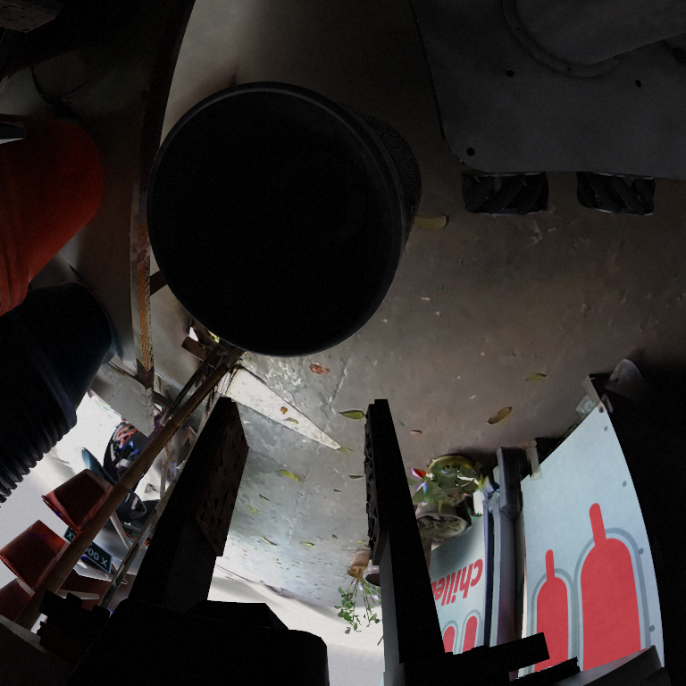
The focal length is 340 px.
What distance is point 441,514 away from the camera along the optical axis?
1.170m

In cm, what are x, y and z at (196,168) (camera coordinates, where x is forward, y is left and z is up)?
(34.4, 17.8, 21.3)

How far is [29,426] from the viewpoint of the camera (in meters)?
0.338

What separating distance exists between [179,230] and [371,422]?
1.278ft

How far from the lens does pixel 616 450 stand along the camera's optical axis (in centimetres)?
61.5

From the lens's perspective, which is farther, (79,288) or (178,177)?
(79,288)

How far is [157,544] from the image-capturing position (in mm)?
59

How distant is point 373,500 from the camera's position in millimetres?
77

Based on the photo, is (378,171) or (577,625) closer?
(378,171)

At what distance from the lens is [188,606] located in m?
0.057

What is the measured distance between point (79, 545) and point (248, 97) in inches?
31.93

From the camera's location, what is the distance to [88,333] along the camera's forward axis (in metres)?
0.482

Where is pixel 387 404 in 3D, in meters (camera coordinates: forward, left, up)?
(0.104, -0.014, -0.019)

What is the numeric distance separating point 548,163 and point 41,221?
2.232 feet

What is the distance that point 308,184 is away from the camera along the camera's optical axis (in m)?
0.443

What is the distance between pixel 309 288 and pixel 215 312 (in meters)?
0.131

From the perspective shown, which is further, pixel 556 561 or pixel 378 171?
pixel 556 561
